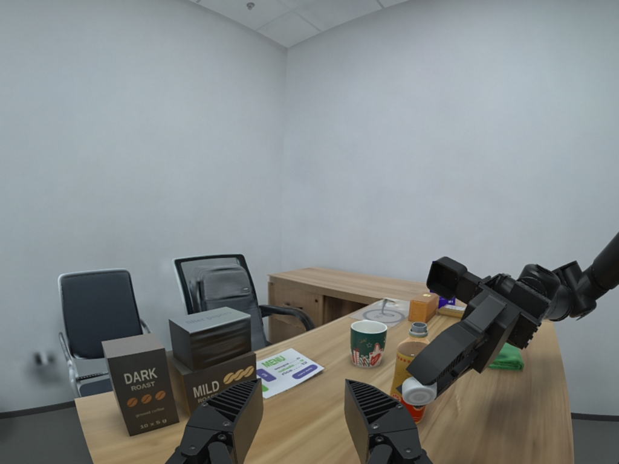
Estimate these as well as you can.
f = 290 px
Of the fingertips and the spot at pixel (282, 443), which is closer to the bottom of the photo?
The spot at pixel (282, 443) is nearer the bottom of the photo than the fingertips.

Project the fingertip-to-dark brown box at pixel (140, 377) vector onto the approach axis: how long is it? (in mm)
195mm along the approach axis.

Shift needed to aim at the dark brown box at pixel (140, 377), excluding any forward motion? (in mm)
256mm left and 106mm down to line up with the dark brown box at pixel (140, 377).

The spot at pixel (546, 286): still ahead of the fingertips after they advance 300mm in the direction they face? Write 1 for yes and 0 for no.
0

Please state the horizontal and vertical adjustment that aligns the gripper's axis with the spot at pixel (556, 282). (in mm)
392mm right and 37mm up, roughly.

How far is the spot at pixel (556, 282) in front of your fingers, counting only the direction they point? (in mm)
I'd say 165mm.

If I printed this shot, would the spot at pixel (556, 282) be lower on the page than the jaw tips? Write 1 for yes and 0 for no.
0.

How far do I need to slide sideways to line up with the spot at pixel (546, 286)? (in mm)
371mm right or so.

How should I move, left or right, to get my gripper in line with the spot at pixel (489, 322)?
From what I can see, right.

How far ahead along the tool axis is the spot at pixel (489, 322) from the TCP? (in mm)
About 66mm.

